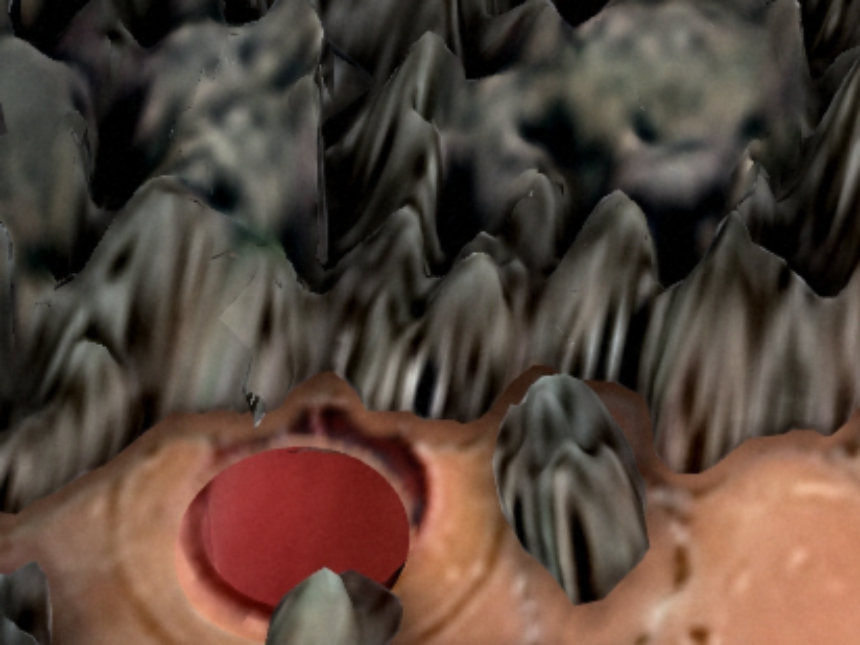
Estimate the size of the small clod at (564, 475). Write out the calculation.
Real span ≈ 2.2 cm
Edge pixels: (522, 401), (623, 577)
Span in the image = √((623 - 522)² + (577 - 401)²) = 203 px
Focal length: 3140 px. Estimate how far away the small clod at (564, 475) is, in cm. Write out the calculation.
Distance from the camera = focal length × real span / span in the image = 3140 × 2.2 / 203 = 34.0 cm
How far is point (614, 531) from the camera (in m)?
0.341
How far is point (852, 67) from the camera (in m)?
0.356
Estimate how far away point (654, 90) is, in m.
0.364
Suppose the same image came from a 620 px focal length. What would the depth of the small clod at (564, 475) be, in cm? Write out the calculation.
Distance from the camera = focal length × real span / span in the image = 620 × 2.2 / 203 = 6.7 cm
